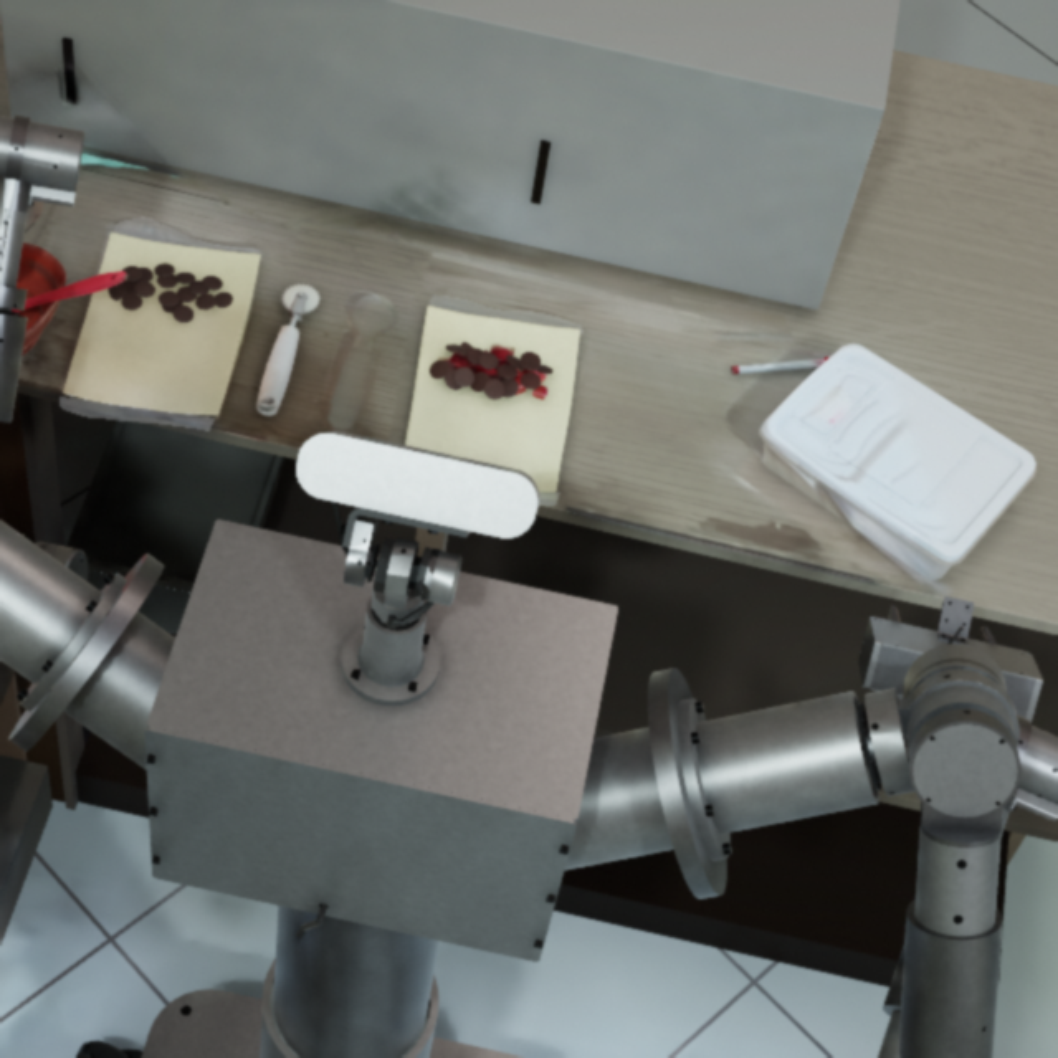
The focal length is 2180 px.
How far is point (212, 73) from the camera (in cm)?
230.4
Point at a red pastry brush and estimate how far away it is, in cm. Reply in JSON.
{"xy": [58, 295], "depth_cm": 221.7}
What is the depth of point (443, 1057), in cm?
250.3
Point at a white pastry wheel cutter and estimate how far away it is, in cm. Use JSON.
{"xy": [285, 354], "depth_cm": 227.0}
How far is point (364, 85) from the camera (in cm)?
227.5
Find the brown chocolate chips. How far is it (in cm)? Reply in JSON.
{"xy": [501, 389], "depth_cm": 228.4}
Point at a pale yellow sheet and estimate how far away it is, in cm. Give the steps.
Position in the image: (181, 372)
Edges: (87, 309), (236, 352)
Span in pixels = sqrt((236 - 87)^2 + (352 - 309)^2) = 155 px
True span: about 16.5 cm
Depth = focal length * true span / span in pixels = 2180 * 16.5 / 155 = 232.1 cm
